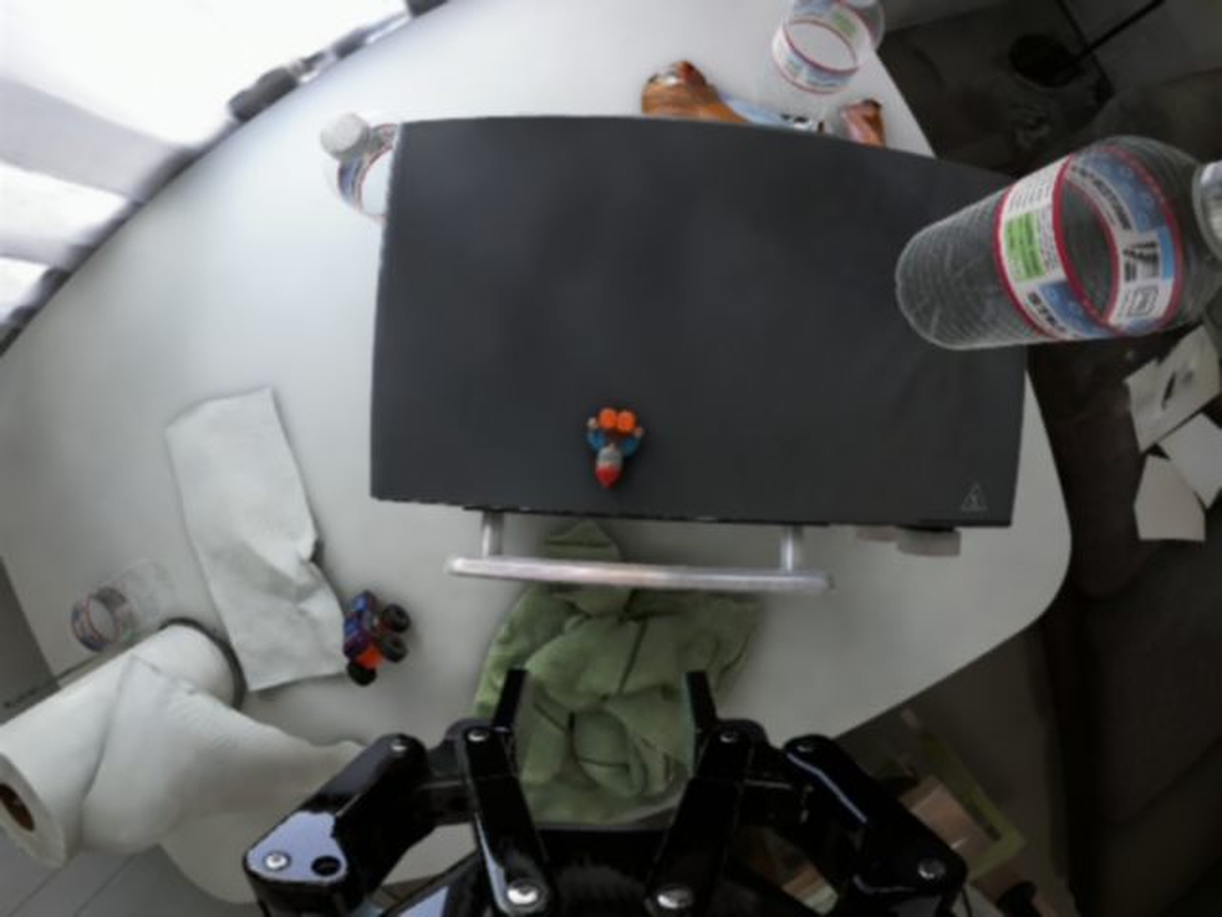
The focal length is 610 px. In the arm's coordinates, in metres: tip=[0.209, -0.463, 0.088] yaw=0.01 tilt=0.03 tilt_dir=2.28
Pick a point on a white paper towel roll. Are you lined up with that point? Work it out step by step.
White paper towel roll: pixel (170, 713)
Going straight down, the gripper lands at: (613, 585)
Error right in the image ≈ -0.363 m
Error up in the image ≈ -0.153 m
Image right, in the arm's axes = (cos(yaw), sin(yaw)) = (cos(0.01), sin(0.01)) = (1.000, 0.010)
Image up, in the arm's axes = (-sin(yaw), cos(yaw)) = (-0.010, 1.000)
Move = error right · image right + error up · image up = -0.363 · (1.000, 0.010) + (-0.153) · (-0.010, 1.000) = (-0.361, -0.157) m
New position = tip + move = (0.209, -0.463) + (-0.361, -0.157) = (-0.152, -0.620) m
Length of the move = √((-0.361)² + (-0.157)²) = 0.394 m
Lined up (within 0.02 m)? 0.394 ≥ 0.02, so no
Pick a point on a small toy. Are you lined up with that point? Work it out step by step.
Small toy: pixel (619, 436)
Going straight down, the gripper lands at: (613, 585)
Error right in the image ≈ 0.003 m
Error up in the image ≈ 0.074 m
Image right, in the arm's axes = (cos(yaw), sin(yaw)) = (cos(0.01), sin(0.01)) = (1.000, 0.010)
Image up, in the arm's axes = (-sin(yaw), cos(yaw)) = (-0.010, 1.000)
Move = error right · image right + error up · image up = 0.003 · (1.000, 0.010) + 0.074 · (-0.010, 1.000) = (0.002, 0.074) m
New position = tip + move = (0.209, -0.463) + (0.002, 0.074) = (0.211, -0.389) m
Length of the move = √(0.002² + 0.074²) = 0.074 m
Lined up (within 0.02 m)? 0.074 ≥ 0.02, so no
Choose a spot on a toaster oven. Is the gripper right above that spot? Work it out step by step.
Toaster oven: pixel (902, 430)
Going straight down, the gripper lands at: (613, 585)
Error right in the image ≈ 0.148 m
Error up in the image ≈ 0.077 m
Image right, in the arm's axes = (cos(yaw), sin(yaw)) = (cos(0.01), sin(0.01)) = (1.000, 0.010)
Image up, in the arm's axes = (-sin(yaw), cos(yaw)) = (-0.010, 1.000)
Move = error right · image right + error up · image up = 0.148 · (1.000, 0.010) + 0.077 · (-0.010, 1.000) = (0.147, 0.078) m
New position = tip + move = (0.209, -0.463) + (0.147, 0.078) = (0.356, -0.385) m
Length of the move = √(0.147² + 0.078²) = 0.166 m
Lined up (within 0.02 m)? 0.166 ≥ 0.02, so no
